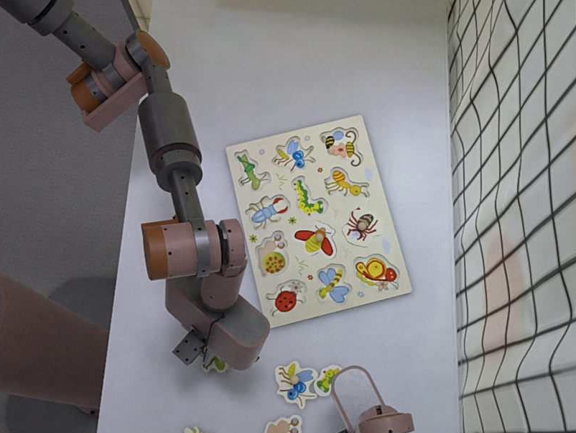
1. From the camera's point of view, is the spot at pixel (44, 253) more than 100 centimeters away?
Yes
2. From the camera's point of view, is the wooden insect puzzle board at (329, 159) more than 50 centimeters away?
Yes
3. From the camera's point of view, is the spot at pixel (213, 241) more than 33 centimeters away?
Yes
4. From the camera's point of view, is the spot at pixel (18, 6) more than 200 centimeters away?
No
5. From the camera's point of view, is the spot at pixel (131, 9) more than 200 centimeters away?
No
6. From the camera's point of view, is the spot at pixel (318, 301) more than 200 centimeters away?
No
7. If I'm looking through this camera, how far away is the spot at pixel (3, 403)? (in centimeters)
168.2 centimeters
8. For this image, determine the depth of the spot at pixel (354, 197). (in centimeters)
102.7 centimeters
